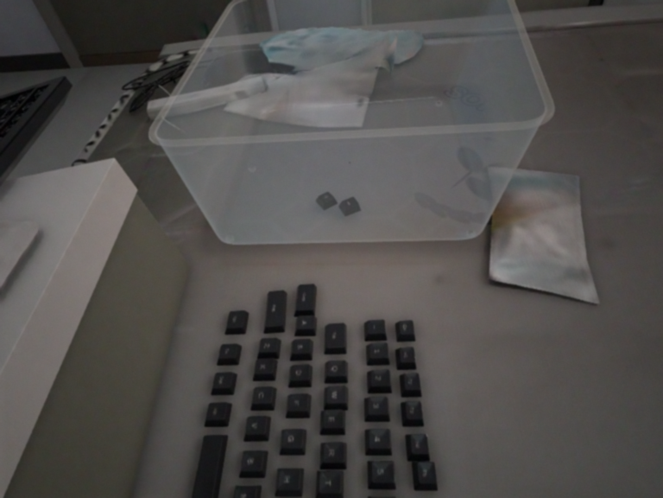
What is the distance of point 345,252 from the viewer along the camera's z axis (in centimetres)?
40.7

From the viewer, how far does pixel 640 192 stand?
0.42 metres

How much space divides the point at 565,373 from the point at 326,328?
0.583ft

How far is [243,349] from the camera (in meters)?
0.35

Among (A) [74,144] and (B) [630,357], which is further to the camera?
(A) [74,144]

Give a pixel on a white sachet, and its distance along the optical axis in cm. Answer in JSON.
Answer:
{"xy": [530, 252], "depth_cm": 37.1}

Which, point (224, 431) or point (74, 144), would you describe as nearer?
point (224, 431)

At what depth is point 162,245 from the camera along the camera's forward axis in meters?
0.37

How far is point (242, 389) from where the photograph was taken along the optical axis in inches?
12.87

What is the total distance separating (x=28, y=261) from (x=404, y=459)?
0.27m

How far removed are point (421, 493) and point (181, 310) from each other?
0.785ft

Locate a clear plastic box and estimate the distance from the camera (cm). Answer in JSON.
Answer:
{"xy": [325, 98], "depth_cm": 56.5}

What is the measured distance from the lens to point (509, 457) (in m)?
0.28

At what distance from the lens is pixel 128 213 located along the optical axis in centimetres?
33.1

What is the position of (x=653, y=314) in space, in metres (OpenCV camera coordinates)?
(0.249, 0.050, 0.334)

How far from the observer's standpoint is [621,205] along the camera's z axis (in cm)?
41.1

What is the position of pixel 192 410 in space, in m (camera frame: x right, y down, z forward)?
(-0.102, 0.119, 0.320)

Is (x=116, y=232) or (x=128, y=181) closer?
(x=116, y=232)

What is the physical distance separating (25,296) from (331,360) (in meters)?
0.20
